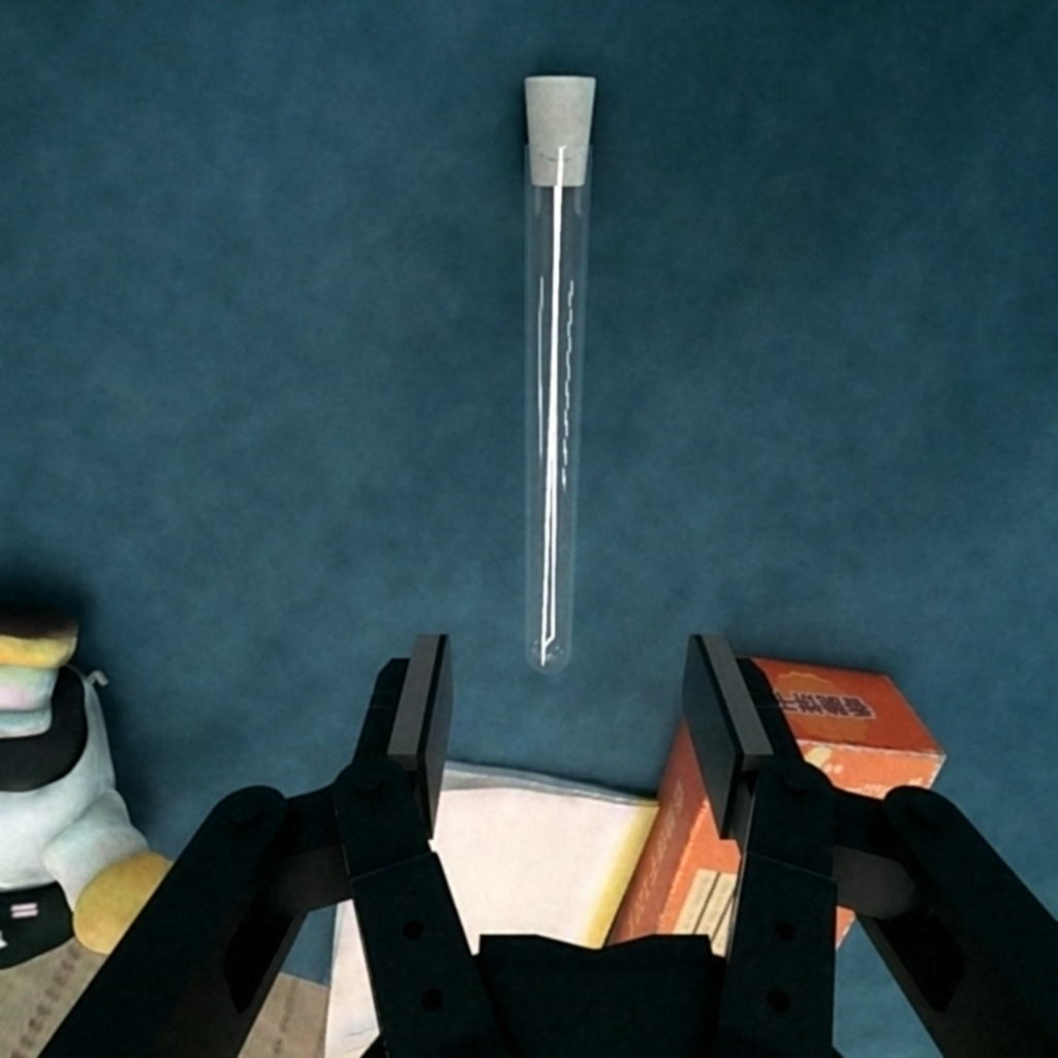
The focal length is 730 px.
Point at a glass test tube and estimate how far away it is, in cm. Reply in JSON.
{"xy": [557, 497], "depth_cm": 25.9}
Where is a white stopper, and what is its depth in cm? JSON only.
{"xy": [560, 104], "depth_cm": 20.1}
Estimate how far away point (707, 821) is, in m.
0.297
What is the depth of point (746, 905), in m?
0.094
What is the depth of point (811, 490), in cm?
28.1
